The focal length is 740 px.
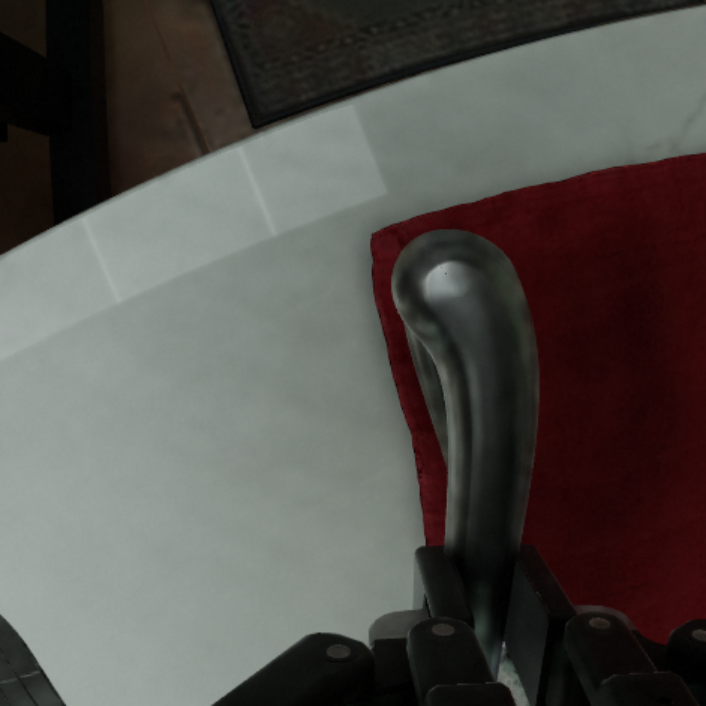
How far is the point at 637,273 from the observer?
263 mm

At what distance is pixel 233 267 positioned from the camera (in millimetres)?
262

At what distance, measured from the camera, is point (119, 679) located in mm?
291

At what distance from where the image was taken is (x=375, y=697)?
106 mm

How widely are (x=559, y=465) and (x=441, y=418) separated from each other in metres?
0.06

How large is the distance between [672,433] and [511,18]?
1.02m

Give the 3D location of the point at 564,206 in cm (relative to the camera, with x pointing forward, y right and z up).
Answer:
(25.8, 7.6, 5.5)

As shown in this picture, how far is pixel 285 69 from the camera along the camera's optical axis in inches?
43.69

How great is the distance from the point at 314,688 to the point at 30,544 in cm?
22.3

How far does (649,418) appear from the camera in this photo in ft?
0.89

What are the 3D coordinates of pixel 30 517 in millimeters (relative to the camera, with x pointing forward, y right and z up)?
(276, -133, -64)

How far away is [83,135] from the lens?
989 millimetres

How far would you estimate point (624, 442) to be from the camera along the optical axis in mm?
274

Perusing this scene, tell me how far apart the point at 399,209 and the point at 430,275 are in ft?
0.42

